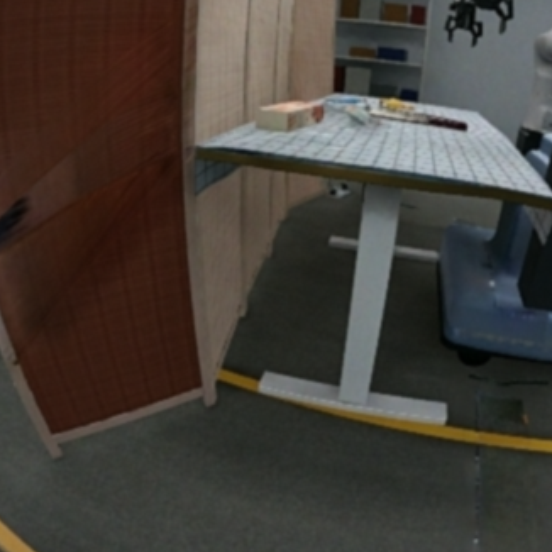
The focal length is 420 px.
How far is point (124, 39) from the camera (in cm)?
66.4
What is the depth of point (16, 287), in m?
0.667
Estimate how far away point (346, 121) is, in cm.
121.0
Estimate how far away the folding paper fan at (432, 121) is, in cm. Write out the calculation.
Physical size: about 31.2 cm
Endpoints: (373, 110), (467, 128)
Size in the image = sqrt((467 - 373)^2 + (128 - 110)^2) = 96 px
Depth = focal length * physical size / size in the image = 420 * 31.2 / 96 = 136.5 cm
